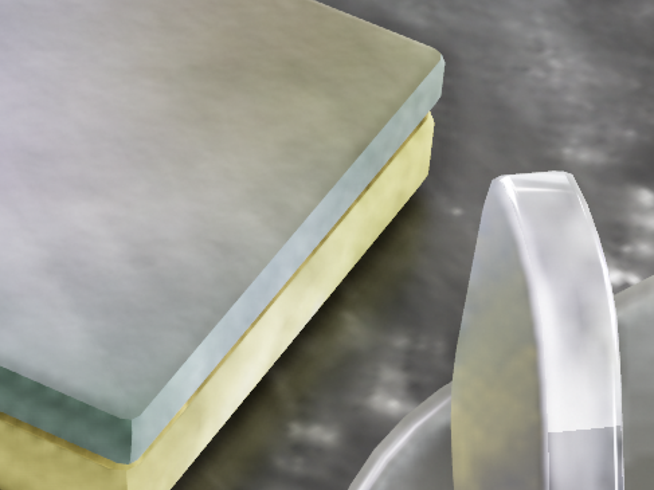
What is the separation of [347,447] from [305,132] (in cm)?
3.4

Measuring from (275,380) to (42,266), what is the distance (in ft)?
0.105

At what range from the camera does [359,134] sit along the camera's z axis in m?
0.457

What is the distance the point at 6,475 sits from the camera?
0.436 m

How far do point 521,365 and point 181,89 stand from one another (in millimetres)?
154

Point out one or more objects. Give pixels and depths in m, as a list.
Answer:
- sponge (79, 177): 0.448 m

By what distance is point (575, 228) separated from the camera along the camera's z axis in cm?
30.9

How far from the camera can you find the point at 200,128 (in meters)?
0.455

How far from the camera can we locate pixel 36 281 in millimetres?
436

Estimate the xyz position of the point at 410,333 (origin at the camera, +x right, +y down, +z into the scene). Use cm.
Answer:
(0.9, 1.0, 46.3)

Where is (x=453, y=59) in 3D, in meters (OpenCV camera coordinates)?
(0.015, -0.021, 0.497)

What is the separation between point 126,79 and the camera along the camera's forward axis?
460mm

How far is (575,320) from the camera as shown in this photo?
0.305m

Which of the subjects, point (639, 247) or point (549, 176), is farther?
point (639, 247)

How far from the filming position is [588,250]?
0.308 m

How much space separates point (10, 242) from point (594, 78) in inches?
3.43

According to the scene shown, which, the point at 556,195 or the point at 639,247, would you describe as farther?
the point at 639,247

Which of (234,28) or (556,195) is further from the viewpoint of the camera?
(234,28)
